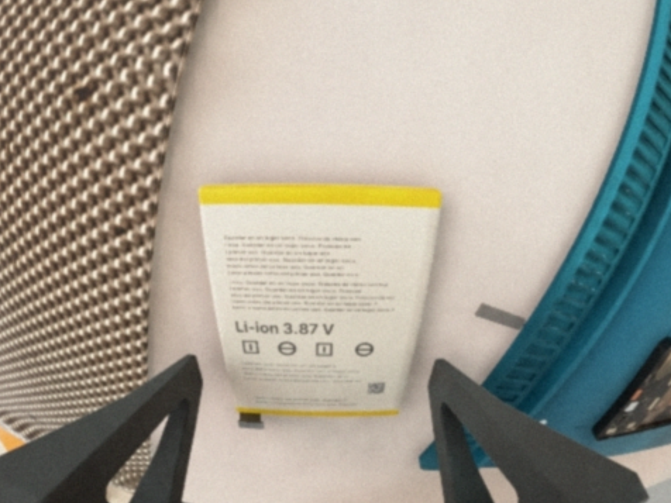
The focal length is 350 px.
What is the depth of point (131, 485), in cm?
16.3
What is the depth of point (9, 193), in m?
0.087
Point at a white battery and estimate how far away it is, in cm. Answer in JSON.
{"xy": [336, 259], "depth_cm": 9.5}
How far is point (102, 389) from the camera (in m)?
0.127
